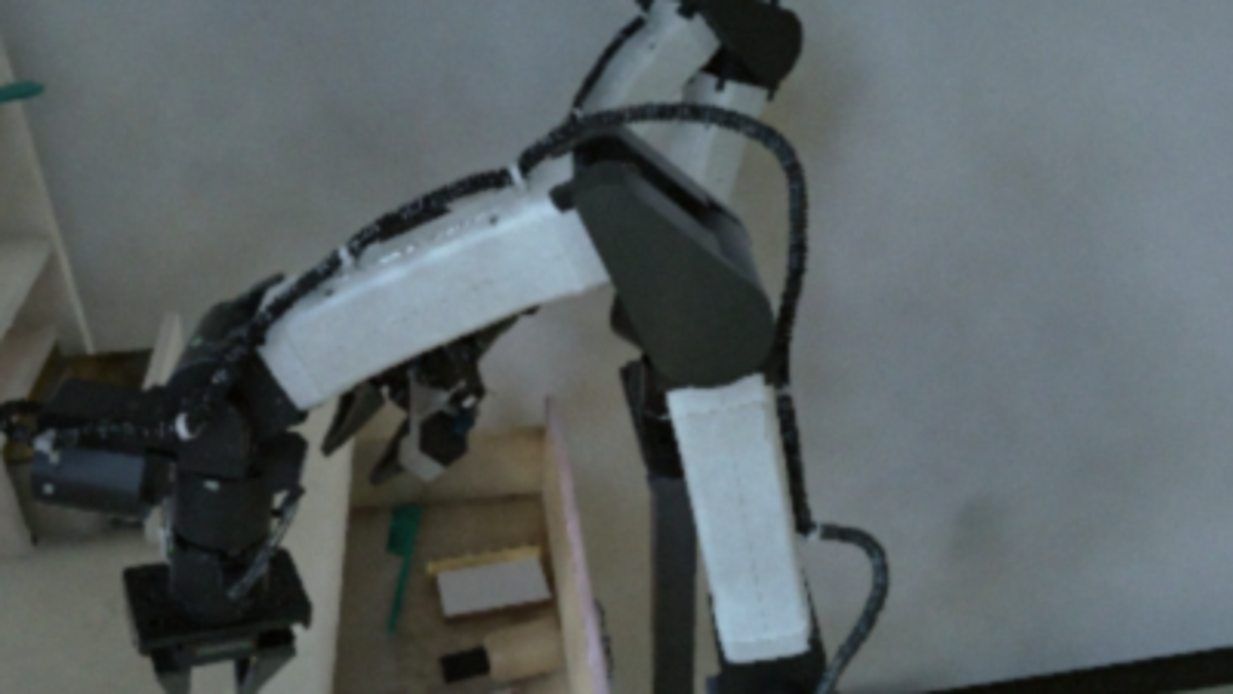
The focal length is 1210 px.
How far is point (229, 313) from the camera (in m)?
0.64
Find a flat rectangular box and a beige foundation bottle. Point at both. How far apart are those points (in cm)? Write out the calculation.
Flat rectangular box: at (479, 581), depth ≈ 119.0 cm
Beige foundation bottle: at (531, 658), depth ≈ 107.5 cm
Offset in the image plane ≈ 7.3 cm
Depth offset = 119.0 − 107.5 = 11.5 cm
Straight-line distance = √(offset in the image plane² + depth offset²) = √(7.3² + 11.5²) = 13.6 cm
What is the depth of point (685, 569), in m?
1.28
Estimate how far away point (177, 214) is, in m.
1.21
